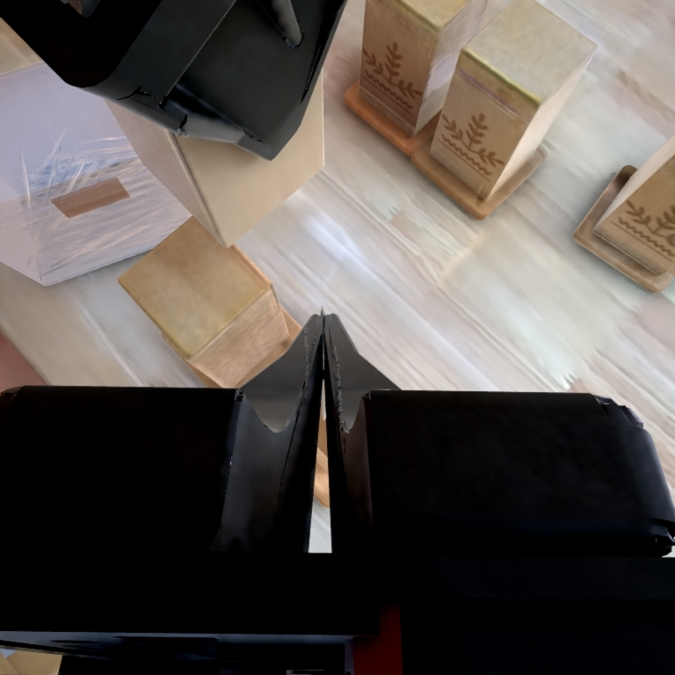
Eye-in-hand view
Input: I'd like to know the distance between the spot at column 316, row 114 and the wooden holder located at column 424, row 133.
Output: 177 millimetres
Input: Looking at this photo, what's the depth of the spot at column 403, row 384?
Output: 278 millimetres
Input: Could you tell me how far apart the spot at column 163, row 82 and the spot at column 403, row 384 really are?
Output: 229 millimetres
